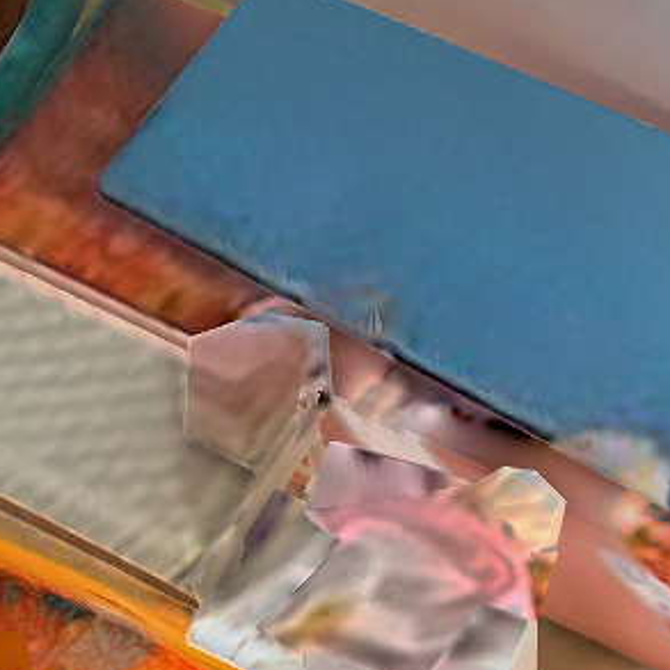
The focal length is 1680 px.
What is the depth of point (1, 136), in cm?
62.6
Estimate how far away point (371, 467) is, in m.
0.549
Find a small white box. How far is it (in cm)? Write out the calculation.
Location: (424, 616)
Edges: (258, 515), (536, 654)
Apparent span = √((536 - 258)² + (654 - 515)²) = 311 px
Actual span ≈ 10.5 cm
Depth = focal length · actual span / apparent span = 1680 · 10.5 / 311 = 56.7 cm
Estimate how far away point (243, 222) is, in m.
0.604
